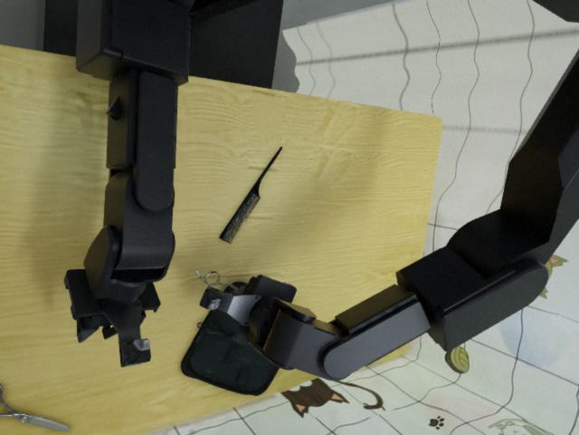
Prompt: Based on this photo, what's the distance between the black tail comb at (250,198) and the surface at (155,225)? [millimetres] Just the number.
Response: 310

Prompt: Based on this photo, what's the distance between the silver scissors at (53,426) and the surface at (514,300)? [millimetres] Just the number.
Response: 696

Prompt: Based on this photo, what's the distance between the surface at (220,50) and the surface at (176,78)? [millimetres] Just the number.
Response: 775

